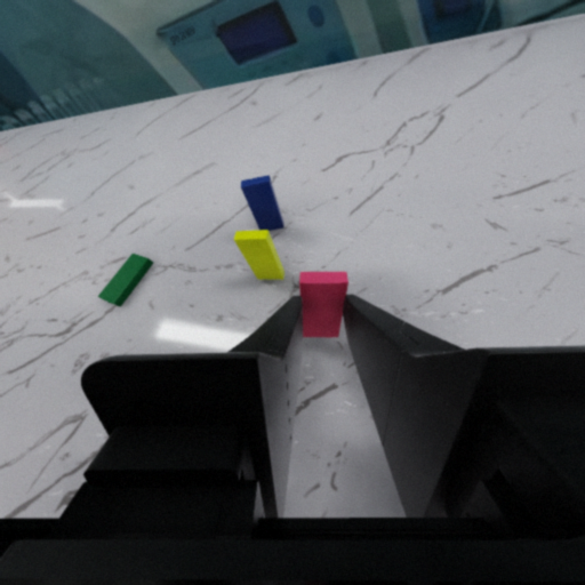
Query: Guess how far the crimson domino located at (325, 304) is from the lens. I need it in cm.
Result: 10.9 centimetres
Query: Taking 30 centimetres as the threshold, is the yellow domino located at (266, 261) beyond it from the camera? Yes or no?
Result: No
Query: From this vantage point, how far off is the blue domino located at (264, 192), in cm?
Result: 16.5 centimetres
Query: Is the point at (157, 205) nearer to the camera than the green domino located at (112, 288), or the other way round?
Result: The green domino located at (112, 288)
